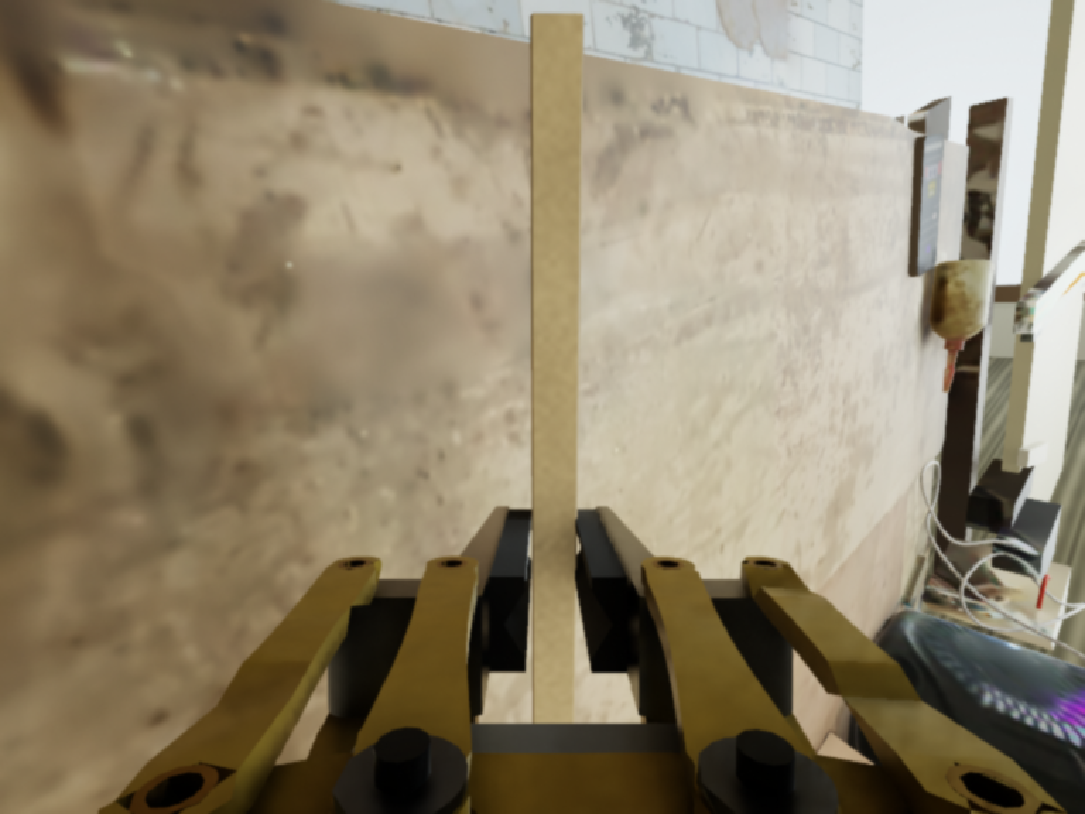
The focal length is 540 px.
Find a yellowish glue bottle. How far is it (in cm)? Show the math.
Pixel: (958, 320)
Endpoints: (951, 382), (965, 260)
Size in pixels = sqrt((965 - 951)^2 + (382 - 260)^2) = 123 px
Actual size: about 16.6 cm
Depth = focal length * actual size / size in pixels = 540 * 16.6 / 123 = 72.9 cm
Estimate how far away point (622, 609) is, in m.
0.112
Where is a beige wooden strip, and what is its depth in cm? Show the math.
Pixel: (554, 409)
Endpoints: (531, 368), (579, 368)
Size in pixels = 579 - 531 = 48 px
Actual size: about 1.4 cm
Depth = focal length * actual size / size in pixels = 540 * 1.4 / 48 = 15.8 cm
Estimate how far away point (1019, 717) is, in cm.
63.4
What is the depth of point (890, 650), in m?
0.749
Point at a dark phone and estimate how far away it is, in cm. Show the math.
Pixel: (921, 211)
Endpoints: (920, 275), (929, 135)
Size in pixels = sqrt((929 - 920)^2 + (275 - 135)^2) = 140 px
Actual size: about 16.4 cm
Depth = focal length * actual size / size in pixels = 540 * 16.4 / 140 = 63.3 cm
